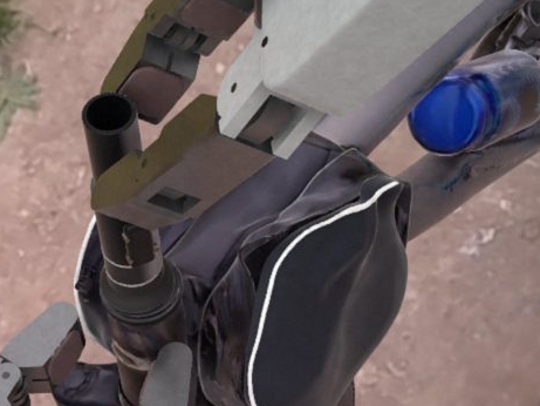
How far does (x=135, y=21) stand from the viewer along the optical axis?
202.1cm

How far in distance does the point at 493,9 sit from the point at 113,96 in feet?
1.456

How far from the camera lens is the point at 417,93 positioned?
1.084m

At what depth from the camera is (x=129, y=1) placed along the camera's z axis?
2034 millimetres

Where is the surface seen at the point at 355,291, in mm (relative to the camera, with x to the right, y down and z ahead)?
(56, 58, 993)

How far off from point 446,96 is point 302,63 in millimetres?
580

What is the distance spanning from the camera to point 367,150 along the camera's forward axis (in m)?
1.055

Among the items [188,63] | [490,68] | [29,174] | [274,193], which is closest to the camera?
[188,63]

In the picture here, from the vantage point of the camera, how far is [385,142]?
6.089 feet

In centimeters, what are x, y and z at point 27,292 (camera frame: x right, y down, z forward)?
(-30.9, 11.4, 192.3)

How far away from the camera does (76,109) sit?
200.3 cm

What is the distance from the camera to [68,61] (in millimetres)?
2028

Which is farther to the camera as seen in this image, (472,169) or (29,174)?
(29,174)

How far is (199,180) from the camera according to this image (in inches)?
28.14

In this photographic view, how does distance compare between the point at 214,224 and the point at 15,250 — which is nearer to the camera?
the point at 214,224

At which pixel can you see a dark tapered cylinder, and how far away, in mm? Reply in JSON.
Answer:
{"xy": [149, 290], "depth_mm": 893}

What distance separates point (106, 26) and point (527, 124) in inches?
33.97

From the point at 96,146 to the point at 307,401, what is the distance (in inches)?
10.90
